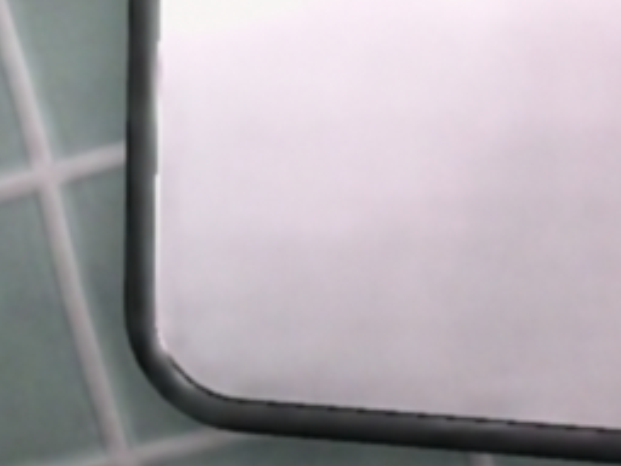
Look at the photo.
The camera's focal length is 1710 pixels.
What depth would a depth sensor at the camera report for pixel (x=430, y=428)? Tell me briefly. Pixel (x=430, y=428) sits about 0.215 metres away.
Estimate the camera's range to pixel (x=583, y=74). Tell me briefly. I'd say 0.205 metres.
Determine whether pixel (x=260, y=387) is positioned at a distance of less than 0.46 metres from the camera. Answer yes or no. Yes
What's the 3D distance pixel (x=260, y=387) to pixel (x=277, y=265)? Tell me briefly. It's about 0.016 metres.
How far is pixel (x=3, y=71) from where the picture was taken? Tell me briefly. I'd estimate 0.225 metres.
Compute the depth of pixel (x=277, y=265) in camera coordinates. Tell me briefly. Approximately 0.217 metres.
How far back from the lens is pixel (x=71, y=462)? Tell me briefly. Its depth is about 0.231 metres.
